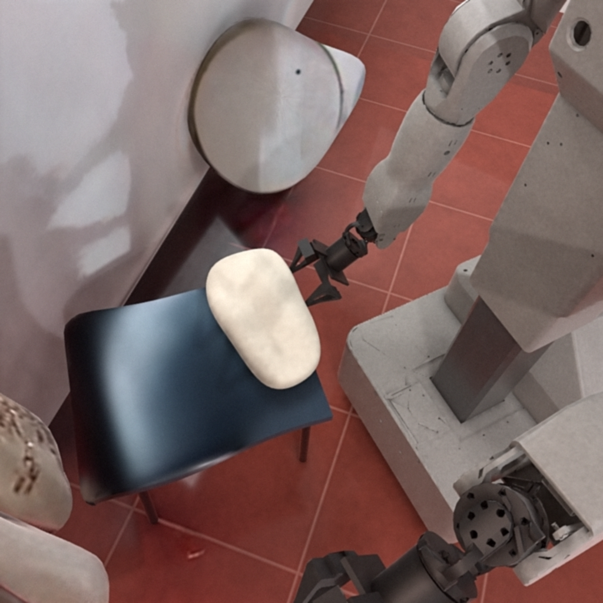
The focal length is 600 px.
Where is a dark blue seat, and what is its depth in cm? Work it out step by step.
Position in the image: (141, 416)
Edges: (74, 427), (318, 376)
Size in the image = sqrt((318 - 74)^2 + (427 - 376)^2) = 249 px
Physical size ≈ 47.5 cm
Distance = focal length * physical size / size in the image = 600 * 47.5 / 249 = 114.5 cm
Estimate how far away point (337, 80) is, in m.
2.18
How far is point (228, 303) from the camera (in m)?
1.22
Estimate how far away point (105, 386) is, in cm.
117.1
